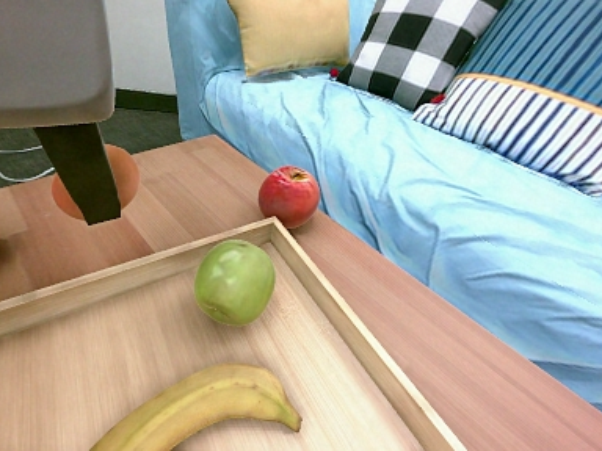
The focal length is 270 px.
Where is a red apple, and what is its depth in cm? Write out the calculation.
Position in the image: (297, 199)
Edge pixels: (262, 183), (316, 210)
Size in the image = √((316 - 262)² + (210 - 183)²) = 60 px
Real size ≈ 7.3 cm
Distance from the camera = focal length × real size / size in the image = 270 × 7.3 / 60 = 32.9 cm
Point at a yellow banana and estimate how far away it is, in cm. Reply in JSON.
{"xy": [185, 398], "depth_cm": 17.8}
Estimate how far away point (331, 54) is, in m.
0.93
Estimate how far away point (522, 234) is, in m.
0.46
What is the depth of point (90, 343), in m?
0.23
